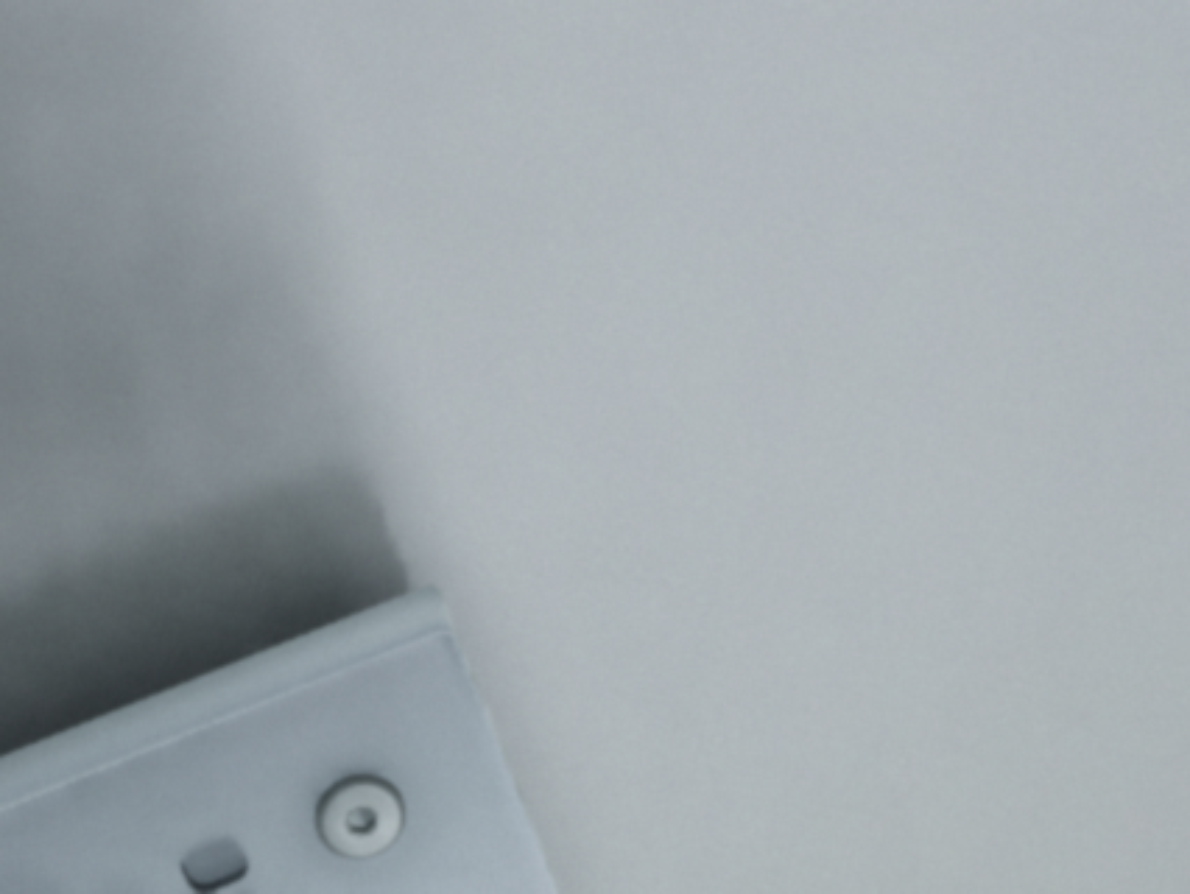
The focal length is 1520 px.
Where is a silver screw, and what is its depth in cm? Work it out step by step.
Position in the image: (353, 828)
Endpoints: (316, 817), (405, 817)
Size in the image = 405 - 316 = 89 px
Real size ≈ 1.0 cm
Distance from the camera = focal length · real size / size in the image = 1520 · 1.0 / 89 = 17.1 cm
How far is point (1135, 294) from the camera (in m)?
0.23
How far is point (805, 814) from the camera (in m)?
0.24
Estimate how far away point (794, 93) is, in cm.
21.1
